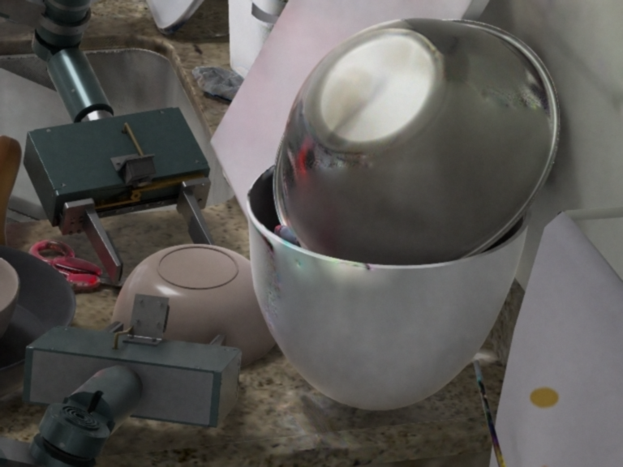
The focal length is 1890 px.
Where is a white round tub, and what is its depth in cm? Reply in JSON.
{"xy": [338, 316], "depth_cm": 143.5}
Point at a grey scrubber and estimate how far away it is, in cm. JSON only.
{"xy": [215, 77], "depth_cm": 209.3}
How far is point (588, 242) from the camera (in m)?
1.273
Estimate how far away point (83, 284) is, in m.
1.691
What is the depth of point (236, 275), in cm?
160.8
